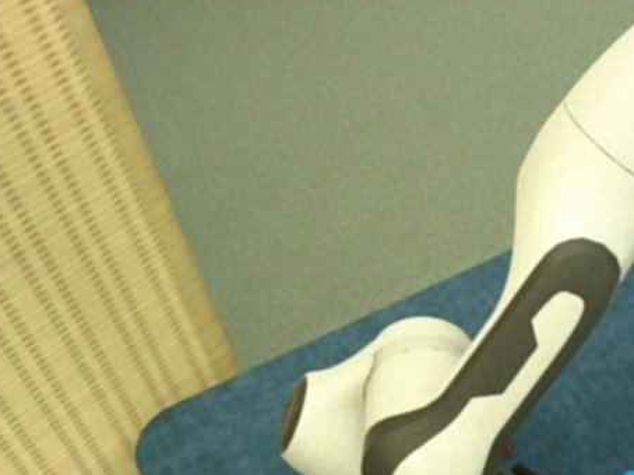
Looking at this photo, what's the depth of pixel (x=238, y=249)? Answer: 2.73 m
closest to cam between pixel (x=492, y=141) and pixel (x=555, y=302)? Answer: pixel (x=555, y=302)
Camera distance of pixel (x=266, y=292)? Answer: 2.59 m
What's farther from the viewpoint: pixel (x=623, y=442) or pixel (x=524, y=379)? Answer: pixel (x=623, y=442)
Distance between pixel (x=623, y=442) and pixel (x=556, y=464) please Answer: 0.08 m
What depth would a depth sensor at the camera report for pixel (x=556, y=464)? Answer: 1.21 m
